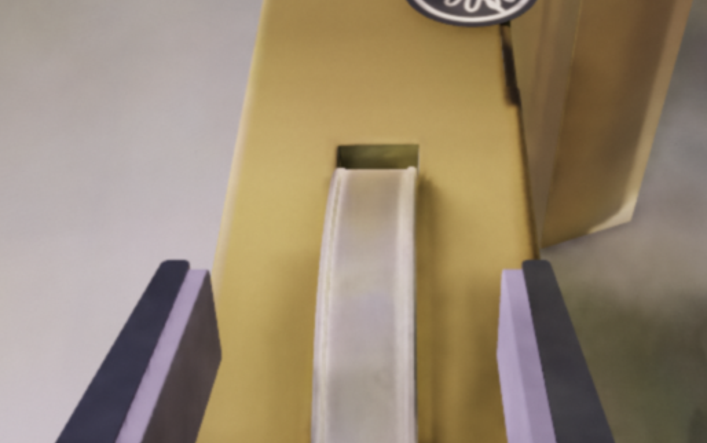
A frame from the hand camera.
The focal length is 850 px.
How far back from the lens is the spot at x=670, y=41, in cm? Leave out the unit.
46.2

How far away does the spot at x=435, y=80 sit from the point where this was shot, in cm? Leave out the unit.
22.0

does the spot at x=703, y=189 sit further than 150 cm away from the lens
(yes/no)
no

Camera distance of the spot at x=453, y=50, in cm? Leave out the unit.
22.8

I want to know how far the spot at x=134, y=303 is from the camera. Report lengths in cm. Leave out the unit.
56.6

I'm wondering how far the spot at x=453, y=50 is from the spot at x=110, y=332. Report lengths in cm. Leave out the unit.
38.9

Can you measure the spot at x=134, y=303 to the spot at x=614, y=300, in cm? Leave out the unit.
31.2

How far away from the viewer does the spot at x=110, y=332 sit, in cm? Leave out the unit.
55.2

